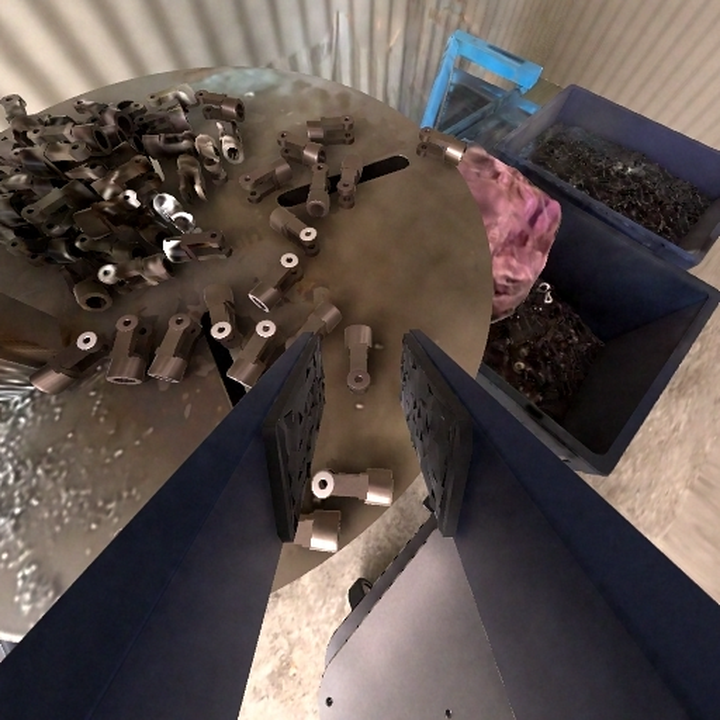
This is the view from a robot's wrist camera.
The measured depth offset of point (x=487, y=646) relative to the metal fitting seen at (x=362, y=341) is 0.362 meters.
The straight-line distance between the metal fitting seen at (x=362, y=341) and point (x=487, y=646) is 0.686 meters.
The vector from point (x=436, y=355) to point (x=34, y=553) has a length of 0.179 meters.
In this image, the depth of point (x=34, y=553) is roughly 0.110 meters.
